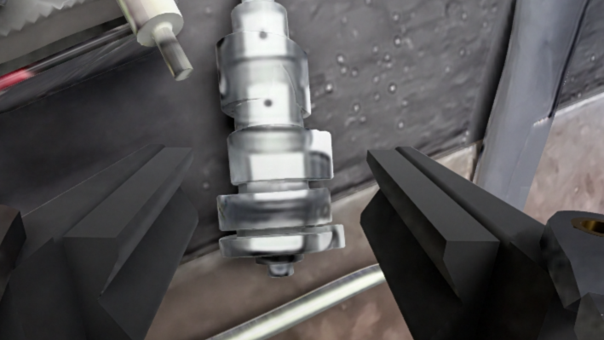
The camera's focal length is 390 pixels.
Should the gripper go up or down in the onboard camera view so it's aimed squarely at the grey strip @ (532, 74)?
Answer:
up
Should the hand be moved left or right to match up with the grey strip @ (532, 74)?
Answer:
right
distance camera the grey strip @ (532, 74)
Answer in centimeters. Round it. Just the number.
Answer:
16
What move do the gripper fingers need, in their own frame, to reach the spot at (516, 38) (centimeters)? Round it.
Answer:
right 9, then up 4, then forward 7
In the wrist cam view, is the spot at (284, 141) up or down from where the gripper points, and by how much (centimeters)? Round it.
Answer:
up 1
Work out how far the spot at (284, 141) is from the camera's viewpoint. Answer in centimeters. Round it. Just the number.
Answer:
11
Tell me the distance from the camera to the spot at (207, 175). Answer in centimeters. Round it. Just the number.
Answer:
14
